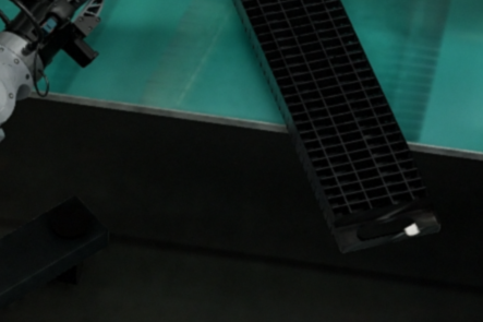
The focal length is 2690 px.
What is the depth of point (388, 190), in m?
3.286
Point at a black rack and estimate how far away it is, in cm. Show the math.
Pixel: (353, 133)
Opposite edges: (284, 123), (379, 83)
Size in pixels = √((379 − 284)² + (123 − 83)²) = 103 px
Physical size ≈ 13.3 cm
Depth = focal length × physical size / size in pixels = 2690 × 13.3 / 103 = 347.3 cm
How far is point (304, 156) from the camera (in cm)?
332.5
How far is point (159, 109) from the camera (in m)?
3.399
